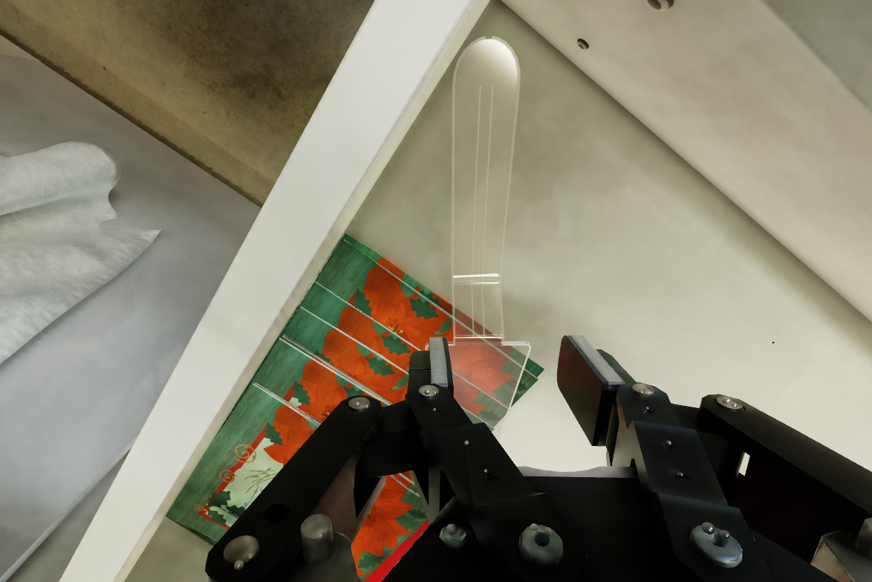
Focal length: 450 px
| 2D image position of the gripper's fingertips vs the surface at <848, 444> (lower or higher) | higher |
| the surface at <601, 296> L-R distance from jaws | right: 61 mm |
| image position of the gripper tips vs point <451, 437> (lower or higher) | higher |
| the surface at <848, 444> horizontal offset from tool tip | right: 213 mm |
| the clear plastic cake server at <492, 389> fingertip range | 63 mm |
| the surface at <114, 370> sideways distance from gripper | left: 261 mm |
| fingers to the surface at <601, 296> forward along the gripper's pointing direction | 64 mm |
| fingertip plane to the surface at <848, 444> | 63 mm |
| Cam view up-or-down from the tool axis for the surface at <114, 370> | down |
